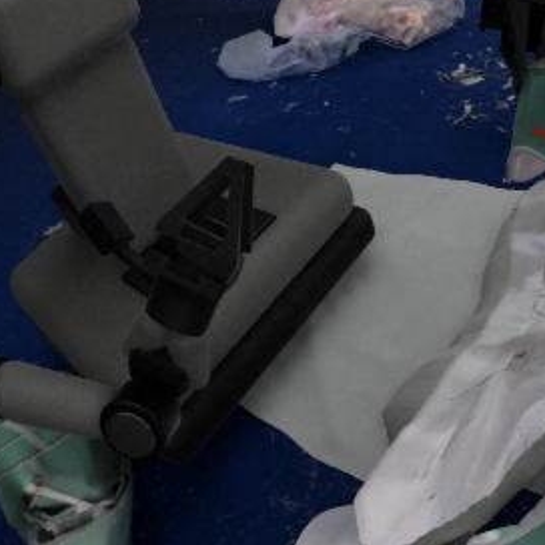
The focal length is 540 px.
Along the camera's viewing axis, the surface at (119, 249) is 45.2 centimeters out.
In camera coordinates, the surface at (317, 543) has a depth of 61.6 centimeters.
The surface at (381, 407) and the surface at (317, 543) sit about 20.9 centimeters from each other.
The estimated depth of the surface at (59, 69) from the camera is 56.3 centimeters.
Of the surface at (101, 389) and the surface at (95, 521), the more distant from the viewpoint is the surface at (95, 521).
